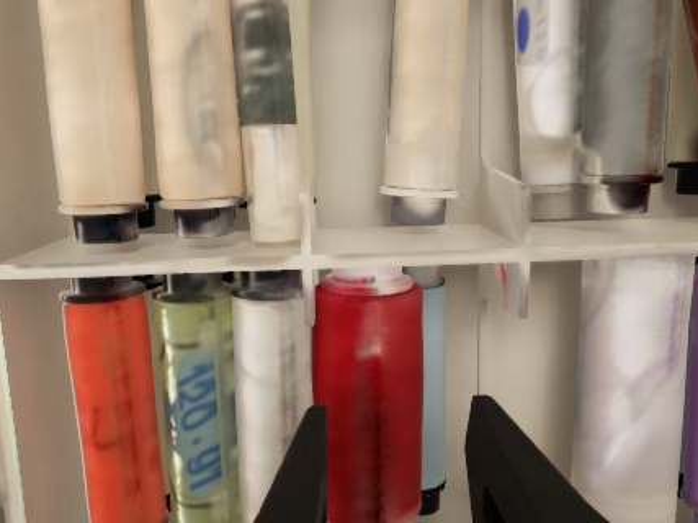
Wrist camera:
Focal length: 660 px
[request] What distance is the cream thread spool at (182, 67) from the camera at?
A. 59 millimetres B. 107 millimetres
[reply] B
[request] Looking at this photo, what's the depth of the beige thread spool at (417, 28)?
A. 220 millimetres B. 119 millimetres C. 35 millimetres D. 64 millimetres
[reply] B
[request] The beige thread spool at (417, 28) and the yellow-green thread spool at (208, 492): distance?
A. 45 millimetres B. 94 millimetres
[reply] B
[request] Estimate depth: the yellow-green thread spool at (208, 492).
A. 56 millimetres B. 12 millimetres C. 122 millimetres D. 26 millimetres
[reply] C
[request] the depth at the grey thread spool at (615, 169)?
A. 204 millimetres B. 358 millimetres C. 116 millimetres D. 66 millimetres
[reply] C
